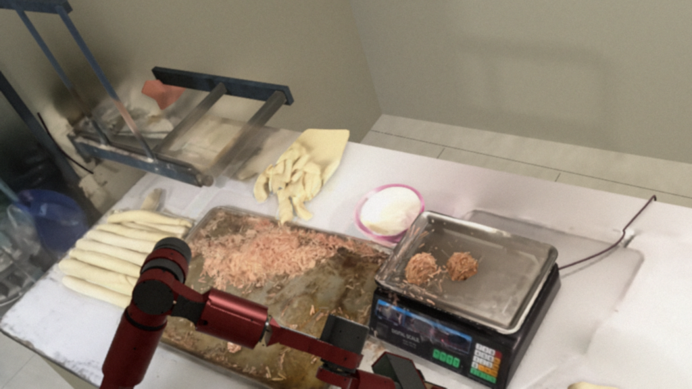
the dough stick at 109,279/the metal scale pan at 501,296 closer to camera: the metal scale pan
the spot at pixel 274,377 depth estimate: 150 centimeters
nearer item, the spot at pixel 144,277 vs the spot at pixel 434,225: the spot at pixel 144,277
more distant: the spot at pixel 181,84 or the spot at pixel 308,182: the spot at pixel 181,84
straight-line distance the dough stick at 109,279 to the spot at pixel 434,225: 89 centimeters
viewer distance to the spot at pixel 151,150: 191 centimeters
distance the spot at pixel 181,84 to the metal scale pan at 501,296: 142 centimeters
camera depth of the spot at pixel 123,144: 202 centimeters
